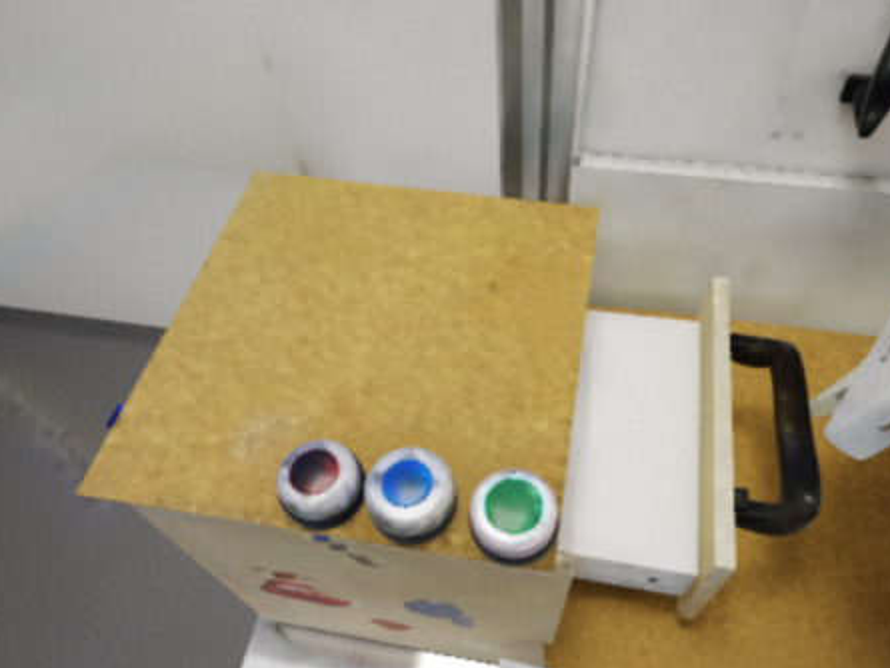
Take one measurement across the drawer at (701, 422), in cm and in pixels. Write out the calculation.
Physical size ≈ 35.8 cm
Endpoints: (678, 615), (719, 278)
Size in pixels = √((719 − 678)² + (615 − 278)²) = 339 px
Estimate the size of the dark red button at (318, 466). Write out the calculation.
Physical size ≈ 3.8 cm
Endpoints: (296, 490), (331, 454)
Size in pixels = √((331 − 296)² + (490 − 454)²) = 50 px
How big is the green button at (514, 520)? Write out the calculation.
Physical size ≈ 7.3 cm
Endpoints: (514, 468), (514, 566)
Size in pixels = 566 − 468 = 98 px
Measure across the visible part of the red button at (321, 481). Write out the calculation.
Physical size ≈ 7.1 cm
Endpoints: (321, 440), (321, 530)
Size in pixels = 530 − 440 = 90 px
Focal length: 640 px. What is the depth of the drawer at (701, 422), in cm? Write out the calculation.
Distance = focal length × physical size ÷ size in pixels = 640 × 35.8 ÷ 339 = 67.6 cm
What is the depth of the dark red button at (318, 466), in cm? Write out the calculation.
Distance = focal length × physical size ÷ size in pixels = 640 × 3.8 ÷ 50 = 48.6 cm
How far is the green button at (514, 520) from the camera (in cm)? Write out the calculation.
Distance = focal length × physical size ÷ size in pixels = 640 × 7.3 ÷ 98 = 47.7 cm
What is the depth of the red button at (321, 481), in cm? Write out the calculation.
Distance = focal length × physical size ÷ size in pixels = 640 × 7.1 ÷ 90 = 50.5 cm
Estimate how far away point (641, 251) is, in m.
0.819
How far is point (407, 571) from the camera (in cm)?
56.1
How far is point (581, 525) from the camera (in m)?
0.624
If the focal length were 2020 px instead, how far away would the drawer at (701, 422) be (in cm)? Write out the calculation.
Distance = focal length × physical size ÷ size in pixels = 2020 × 35.8 ÷ 339 = 213.3 cm
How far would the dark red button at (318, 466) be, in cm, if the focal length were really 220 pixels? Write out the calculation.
Distance = focal length × physical size ÷ size in pixels = 220 × 3.8 ÷ 50 = 16.7 cm
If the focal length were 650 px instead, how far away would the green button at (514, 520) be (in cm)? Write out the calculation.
Distance = focal length × physical size ÷ size in pixels = 650 × 7.3 ÷ 98 = 48.4 cm
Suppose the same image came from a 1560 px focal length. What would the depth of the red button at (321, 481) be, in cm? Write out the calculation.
Distance = focal length × physical size ÷ size in pixels = 1560 × 7.1 ÷ 90 = 123.1 cm
